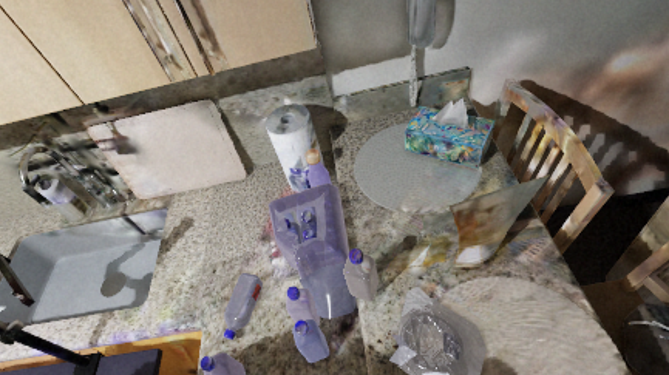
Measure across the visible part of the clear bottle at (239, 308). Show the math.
True size ≈ 15.9 cm
Edge pixels: (231, 329), (253, 274)
Size in the image = √((253 - 231)² + (329 - 274)²) = 59 px
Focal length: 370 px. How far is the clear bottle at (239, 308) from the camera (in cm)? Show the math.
Depth = focal length · true size / size in the image = 370 · 15.9 / 59 = 99.7 cm
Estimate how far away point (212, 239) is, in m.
1.263
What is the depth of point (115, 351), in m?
1.280
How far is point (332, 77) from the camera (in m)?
1.194
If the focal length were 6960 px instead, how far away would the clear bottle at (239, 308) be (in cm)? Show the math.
Depth = focal length · true size / size in the image = 6960 · 15.9 / 59 = 1875.7 cm
